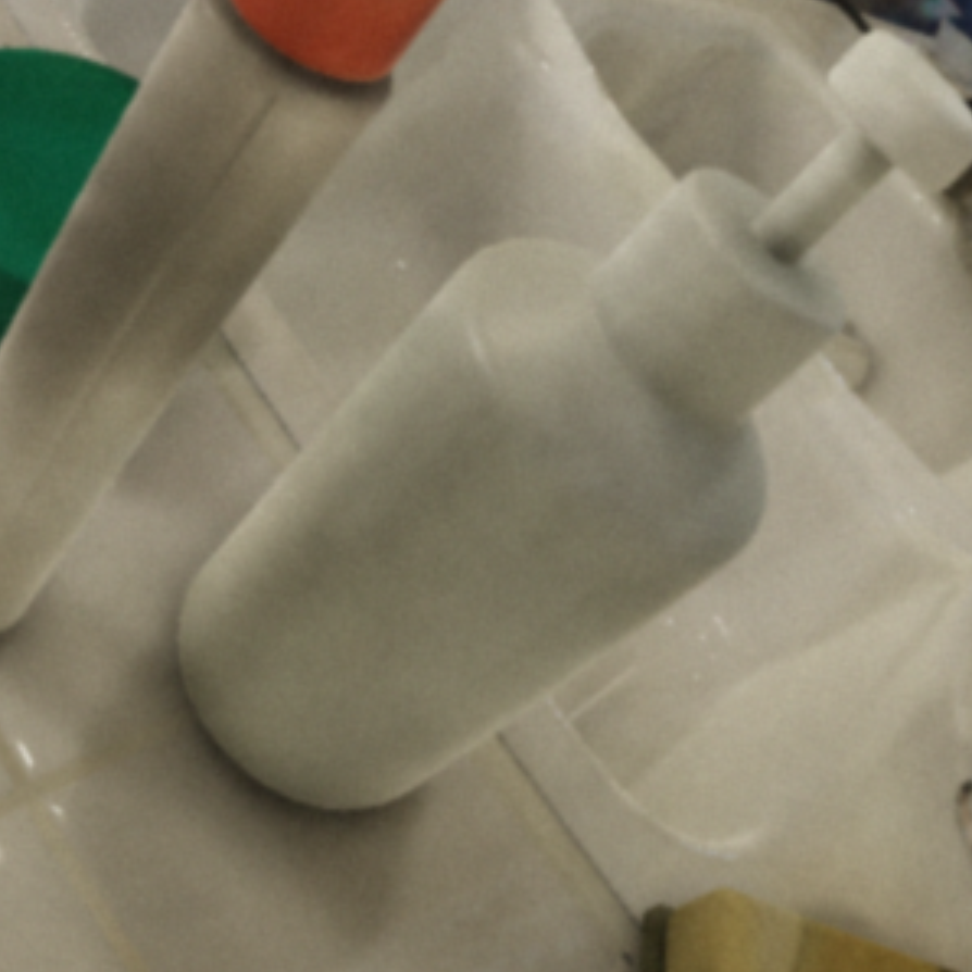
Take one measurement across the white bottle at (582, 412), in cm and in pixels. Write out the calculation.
Actual size ≈ 6.9 cm
Endpoints: (450, 280), (730, 560)
Size in pixels = √((730 - 450)² + (560 - 280)²) = 396 px
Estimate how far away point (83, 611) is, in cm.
25.4
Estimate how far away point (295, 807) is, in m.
0.251
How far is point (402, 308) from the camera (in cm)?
72.7
